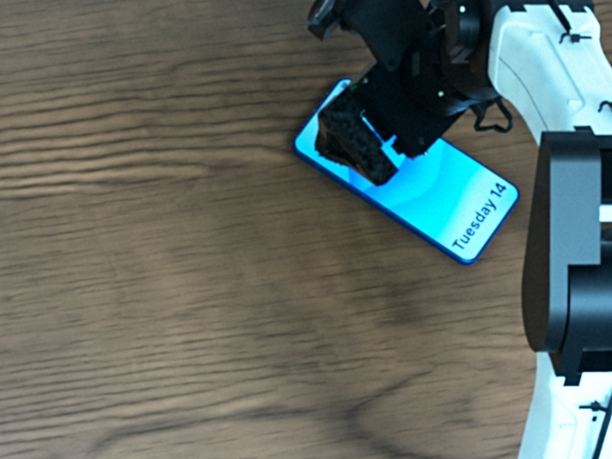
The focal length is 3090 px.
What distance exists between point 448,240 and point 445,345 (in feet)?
0.26

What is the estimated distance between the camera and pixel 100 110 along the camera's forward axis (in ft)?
7.28

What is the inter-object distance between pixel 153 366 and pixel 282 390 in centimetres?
9.1

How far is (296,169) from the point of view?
2.22 metres

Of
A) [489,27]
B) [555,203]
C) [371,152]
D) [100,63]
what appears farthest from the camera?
[100,63]

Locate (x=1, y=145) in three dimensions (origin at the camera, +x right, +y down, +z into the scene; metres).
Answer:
(-0.216, -0.060, 2.193)

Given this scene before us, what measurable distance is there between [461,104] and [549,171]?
0.33 metres

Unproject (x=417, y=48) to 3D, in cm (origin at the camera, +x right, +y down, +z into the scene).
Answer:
(7.4, -12.1, 206.3)

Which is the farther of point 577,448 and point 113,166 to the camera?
point 113,166

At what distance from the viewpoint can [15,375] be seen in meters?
2.12

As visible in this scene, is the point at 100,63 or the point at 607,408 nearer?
the point at 607,408

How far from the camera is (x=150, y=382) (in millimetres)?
2130

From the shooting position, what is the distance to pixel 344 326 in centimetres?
217.1

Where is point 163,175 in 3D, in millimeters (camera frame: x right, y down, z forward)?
(-101, -38, 2202)

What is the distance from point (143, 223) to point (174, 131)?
0.08 m

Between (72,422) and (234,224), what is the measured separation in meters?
0.19

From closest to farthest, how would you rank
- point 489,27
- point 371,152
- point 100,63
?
point 489,27 < point 371,152 < point 100,63

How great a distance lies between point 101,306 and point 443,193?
264 millimetres

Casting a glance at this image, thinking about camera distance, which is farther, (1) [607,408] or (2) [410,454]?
(2) [410,454]

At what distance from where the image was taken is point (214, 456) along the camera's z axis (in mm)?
2113

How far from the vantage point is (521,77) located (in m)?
1.87

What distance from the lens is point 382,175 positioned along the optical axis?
2091 millimetres

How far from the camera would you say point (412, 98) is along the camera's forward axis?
2.07m
